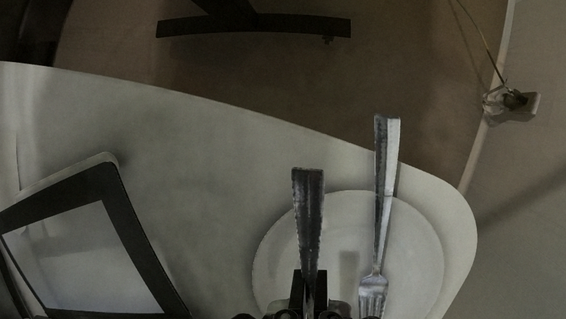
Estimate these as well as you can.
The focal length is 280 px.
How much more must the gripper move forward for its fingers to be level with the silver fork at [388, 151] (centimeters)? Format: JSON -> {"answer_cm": 5.8}
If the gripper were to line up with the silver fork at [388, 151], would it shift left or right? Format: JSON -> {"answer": "right"}
